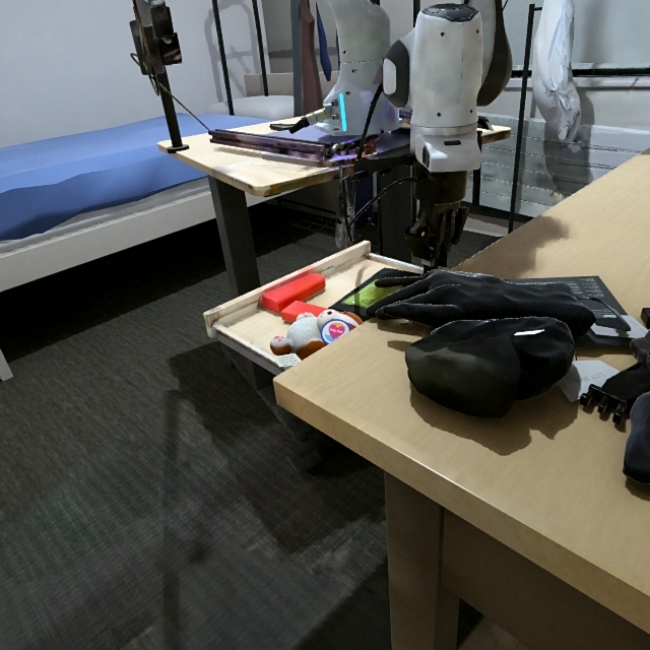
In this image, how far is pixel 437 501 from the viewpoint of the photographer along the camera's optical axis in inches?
15.31

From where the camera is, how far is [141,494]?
138.7cm

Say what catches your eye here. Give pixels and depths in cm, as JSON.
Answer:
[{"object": "black cloth", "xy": [505, 366], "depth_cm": 39.5}]

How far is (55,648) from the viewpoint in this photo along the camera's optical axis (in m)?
1.044

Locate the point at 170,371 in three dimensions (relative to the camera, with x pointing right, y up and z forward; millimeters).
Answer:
(-582, -174, 1904)

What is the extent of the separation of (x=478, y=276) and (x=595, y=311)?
129 mm

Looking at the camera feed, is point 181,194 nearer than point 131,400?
No

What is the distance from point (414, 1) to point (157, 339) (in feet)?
5.751

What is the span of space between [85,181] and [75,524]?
1263 millimetres

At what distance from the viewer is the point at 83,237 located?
199.6 cm

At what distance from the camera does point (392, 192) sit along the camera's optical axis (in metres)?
1.544

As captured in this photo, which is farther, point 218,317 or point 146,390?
point 146,390

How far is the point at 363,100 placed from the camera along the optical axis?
3.521ft

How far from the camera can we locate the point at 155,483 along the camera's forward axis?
1.415m

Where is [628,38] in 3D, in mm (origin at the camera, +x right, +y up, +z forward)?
(1220, 1155, 2039)

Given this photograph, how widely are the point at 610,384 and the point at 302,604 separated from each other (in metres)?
0.896

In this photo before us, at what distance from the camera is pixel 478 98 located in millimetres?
725

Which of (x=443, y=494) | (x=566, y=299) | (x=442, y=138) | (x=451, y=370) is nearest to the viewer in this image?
(x=443, y=494)
